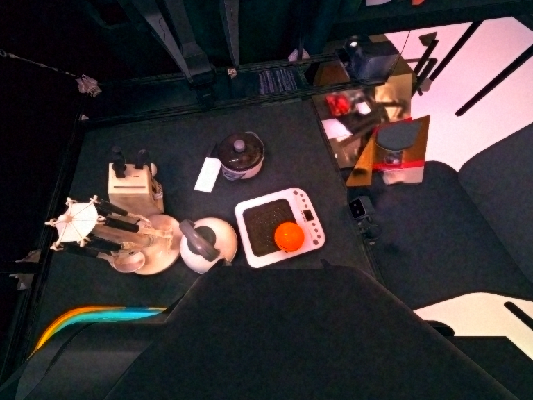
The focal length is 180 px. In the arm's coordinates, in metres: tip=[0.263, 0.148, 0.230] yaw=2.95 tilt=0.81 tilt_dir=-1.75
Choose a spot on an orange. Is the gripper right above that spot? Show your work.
Orange: pixel (286, 232)
Going straight down, the gripper lands at: (270, 272)
Offset right in the image ≈ 0.031 m
Offset up in the image ≈ 0.070 m
Image right, in the arm's axes = (cos(yaw), sin(yaw)) = (cos(2.95), sin(2.95)) = (-0.982, 0.190)
Image up, in the arm's axes = (-sin(yaw), cos(yaw)) = (-0.190, -0.982)
Move = offset right × image right + offset up × image up = 0.031 × (-0.982, 0.190) + 0.070 × (-0.190, -0.982) = (-0.044, -0.063) m
Goal = tip + move = (0.263, 0.148) + (-0.044, -0.063) = (0.219, 0.085) m
Length of the move = √((-0.044)² + (-0.063)²) = 0.077 m
Lined up (within 0.02 m)? 0.077 ≥ 0.02, so no
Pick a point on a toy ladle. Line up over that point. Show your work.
Toy ladle: pixel (132, 263)
Going straight down, the gripper lands at: (270, 272)
Offset right in the image ≈ -0.297 m
Offset up in the image ≈ 0.017 m
Image right, in the arm's axes = (cos(yaw), sin(yaw)) = (cos(2.95), sin(2.95)) = (-0.982, 0.190)
Image up, in the arm's axes = (-sin(yaw), cos(yaw)) = (-0.190, -0.982)
Move = offset right × image right + offset up × image up = -0.297 × (-0.982, 0.190) + 0.017 × (-0.190, -0.982) = (0.288, -0.073) m
Goal = tip + move = (0.263, 0.148) + (0.288, -0.073) = (0.551, 0.075) m
Length of the move = √(0.288² + (-0.073)²) = 0.297 m
Already lined up (within 0.02 m)? 0.297 ≥ 0.02, so no
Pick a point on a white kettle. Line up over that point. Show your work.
White kettle: pixel (212, 255)
Going straight down, the gripper lands at: (270, 272)
Offset right in the image ≈ -0.105 m
Offset up in the image ≈ 0.025 m
Image right, in the arm's axes = (cos(yaw), sin(yaw)) = (cos(2.95), sin(2.95)) = (-0.982, 0.190)
Image up, in the arm's axes = (-sin(yaw), cos(yaw)) = (-0.190, -0.982)
Move = offset right × image right + offset up × image up = -0.105 × (-0.982, 0.190) + 0.025 × (-0.190, -0.982) = (0.098, -0.044) m
Goal = tip + move = (0.263, 0.148) + (0.098, -0.044) = (0.361, 0.104) m
Length of the move = √(0.098² + (-0.044)²) = 0.107 m
Already lined up (within 0.02 m)? 0.107 ≥ 0.02, so no
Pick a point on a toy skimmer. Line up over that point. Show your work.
Toy skimmer: pixel (119, 223)
Going straight down, the gripper lands at: (270, 272)
Offset right in the image ≈ -0.233 m
Offset up in the image ≈ 0.065 m
Image right, in the arm's axes = (cos(yaw), sin(yaw)) = (cos(2.95), sin(2.95)) = (-0.982, 0.190)
Image up, in the arm's axes = (-sin(yaw), cos(yaw)) = (-0.190, -0.982)
Move = offset right × image right + offset up × image up = -0.233 × (-0.982, 0.190) + 0.065 × (-0.190, -0.982) = (0.216, -0.108) m
Goal = tip + move = (0.263, 0.148) + (0.216, -0.108) = (0.479, 0.040) m
Length of the move = √(0.216² + (-0.108)²) = 0.241 m
Already lined up (within 0.02 m)? 0.241 ≥ 0.02, so no
